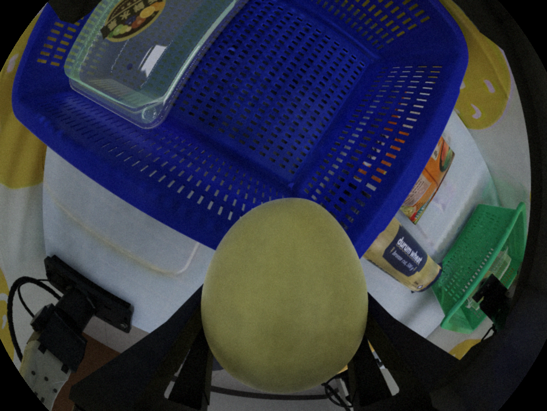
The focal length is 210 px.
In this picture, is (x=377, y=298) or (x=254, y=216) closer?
(x=254, y=216)

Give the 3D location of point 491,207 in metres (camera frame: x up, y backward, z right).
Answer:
(-0.004, -0.238, 0.406)

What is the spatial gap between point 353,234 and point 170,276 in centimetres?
24.4

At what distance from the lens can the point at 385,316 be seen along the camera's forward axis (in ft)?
0.201

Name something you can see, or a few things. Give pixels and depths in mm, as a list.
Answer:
- clear plastic container [137,65]: 102 mm
- blue basket [61,116]: 91 mm
- pale yellow-green fruit [301,297]: 48 mm
- green basket [505,233]: 180 mm

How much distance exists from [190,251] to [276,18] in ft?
0.931

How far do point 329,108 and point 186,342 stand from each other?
0.219 metres

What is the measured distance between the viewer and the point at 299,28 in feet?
0.525

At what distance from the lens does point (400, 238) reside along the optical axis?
22.3cm

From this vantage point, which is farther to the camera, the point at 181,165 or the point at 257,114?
the point at 257,114

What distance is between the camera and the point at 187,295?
26.9 cm

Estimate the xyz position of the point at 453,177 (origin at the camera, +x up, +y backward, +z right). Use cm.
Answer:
(4.6, -25.0, 29.2)

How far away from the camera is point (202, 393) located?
0.061 metres

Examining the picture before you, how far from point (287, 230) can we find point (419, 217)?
0.889ft

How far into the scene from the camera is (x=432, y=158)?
192mm

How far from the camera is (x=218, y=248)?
69 mm

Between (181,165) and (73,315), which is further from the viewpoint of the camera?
(73,315)

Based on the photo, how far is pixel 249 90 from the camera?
7.09 inches
